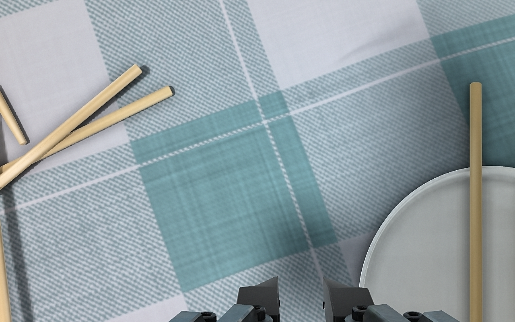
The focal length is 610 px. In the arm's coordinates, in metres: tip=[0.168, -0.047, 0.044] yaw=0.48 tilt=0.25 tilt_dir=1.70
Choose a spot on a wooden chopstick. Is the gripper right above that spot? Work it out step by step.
Wooden chopstick: at (68, 127)
Spot straight below the gripper: (287, 278)
Gap right in the picture ≈ -0.096 m
Gap up in the picture ≈ 0.066 m
Picture right, in the arm's axes = (cos(yaw), sin(yaw)) = (cos(0.48), sin(0.48)) = (0.887, 0.462)
Picture up, in the arm's axes = (-sin(yaw), cos(yaw)) = (-0.462, 0.887)
Move = gap right × picture right + gap up × picture up = -0.096 × (0.887, 0.462) + 0.066 × (-0.462, 0.887) = (-0.116, 0.014) m
New position = tip + move = (0.168, -0.047) + (-0.116, 0.014) = (0.052, -0.033) m
Distance to move = √((-0.116)² + 0.014²) = 0.117 m
Lined up (within 0.02 m)? 0.117 ≥ 0.02, so no
